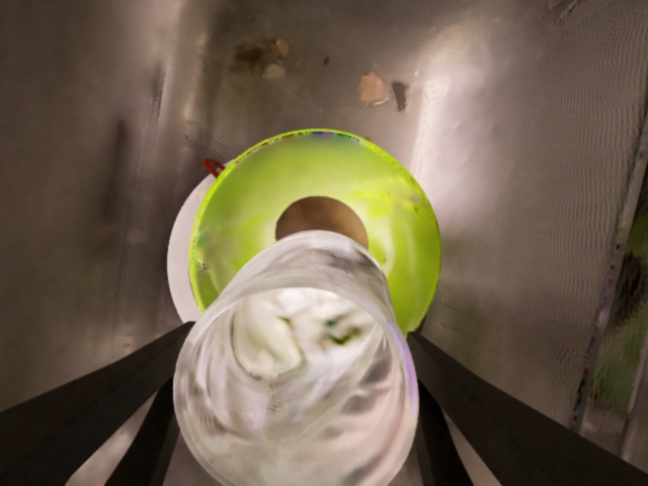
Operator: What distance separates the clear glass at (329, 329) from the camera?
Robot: approximately 0.204 m
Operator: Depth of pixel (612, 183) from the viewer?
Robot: approximately 0.175 m
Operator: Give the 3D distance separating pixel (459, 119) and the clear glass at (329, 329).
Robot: approximately 0.197 m
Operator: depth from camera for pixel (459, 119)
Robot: approximately 0.283 m
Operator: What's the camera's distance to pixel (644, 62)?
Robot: approximately 0.169 m
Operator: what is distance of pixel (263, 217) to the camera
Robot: approximately 0.267 m
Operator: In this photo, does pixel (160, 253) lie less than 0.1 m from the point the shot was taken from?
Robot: no
